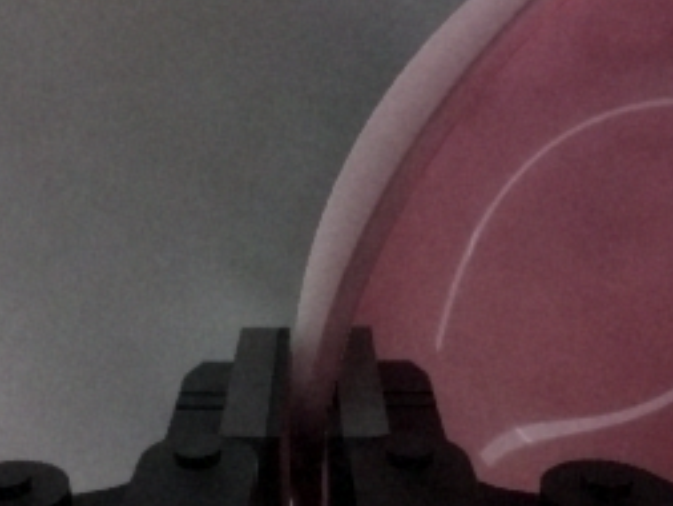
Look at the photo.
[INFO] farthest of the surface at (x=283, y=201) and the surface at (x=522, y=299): The surface at (x=283, y=201)
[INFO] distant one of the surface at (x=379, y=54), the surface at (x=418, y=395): The surface at (x=379, y=54)
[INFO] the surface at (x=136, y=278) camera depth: 23.9cm
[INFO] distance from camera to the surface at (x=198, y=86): 23.2cm
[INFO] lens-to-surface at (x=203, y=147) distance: 23.6cm
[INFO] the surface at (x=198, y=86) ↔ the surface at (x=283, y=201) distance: 2.9cm
